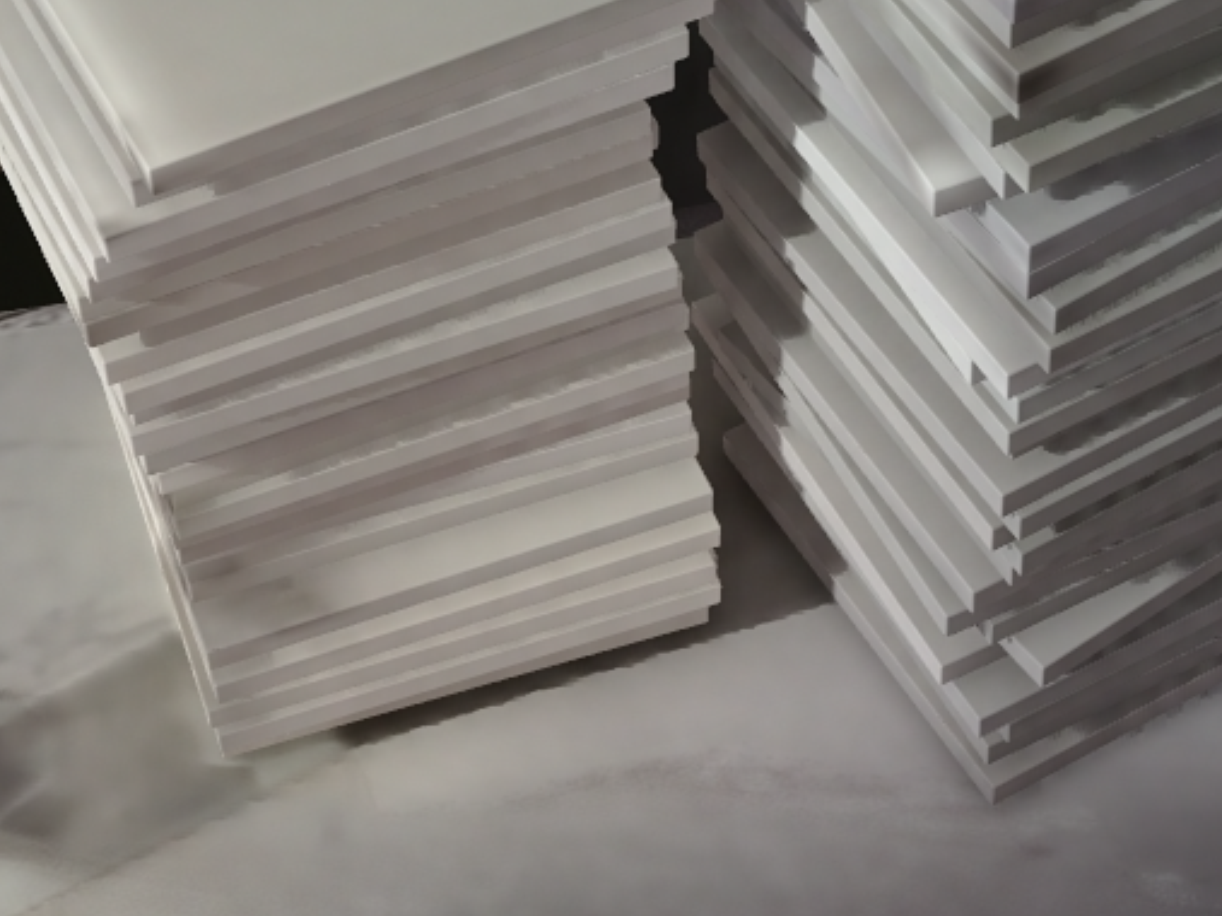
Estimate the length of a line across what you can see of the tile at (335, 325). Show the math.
Real span ~ 15.2 cm
Endpoints: (121, 402), (672, 205)
Span in pixels = sqrt((672 - 121)**2 + (402 - 205)**2) = 585 px
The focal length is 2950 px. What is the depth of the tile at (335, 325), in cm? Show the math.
Distance from the camera = focal length * real span / span in pixels = 2950 * 15.2 / 585 = 76.6 cm
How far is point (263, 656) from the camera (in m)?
0.826
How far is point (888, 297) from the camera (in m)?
0.773
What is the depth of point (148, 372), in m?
0.736
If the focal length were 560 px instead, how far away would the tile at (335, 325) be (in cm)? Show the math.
Distance from the camera = focal length * real span / span in pixels = 560 * 15.2 / 585 = 14.6 cm
